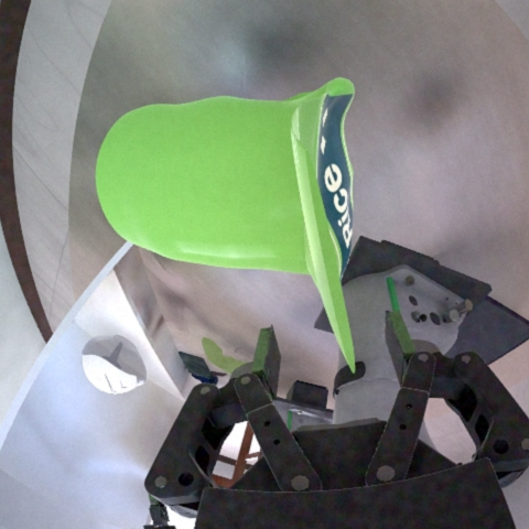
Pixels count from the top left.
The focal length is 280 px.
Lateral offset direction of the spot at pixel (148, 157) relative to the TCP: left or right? left
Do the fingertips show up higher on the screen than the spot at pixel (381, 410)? yes
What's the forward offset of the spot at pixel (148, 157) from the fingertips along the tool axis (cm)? about 15.4 centimeters
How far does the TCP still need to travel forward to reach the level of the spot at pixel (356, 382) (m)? about 0.081 meters
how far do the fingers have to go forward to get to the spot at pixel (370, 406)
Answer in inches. about 1.8 inches
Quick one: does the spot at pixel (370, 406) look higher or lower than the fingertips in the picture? lower
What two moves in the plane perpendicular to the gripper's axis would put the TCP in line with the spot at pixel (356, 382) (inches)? 1.7 inches to the right and 5.5 inches down
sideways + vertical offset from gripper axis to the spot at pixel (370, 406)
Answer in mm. 53 millimeters to the right and 140 millimeters down
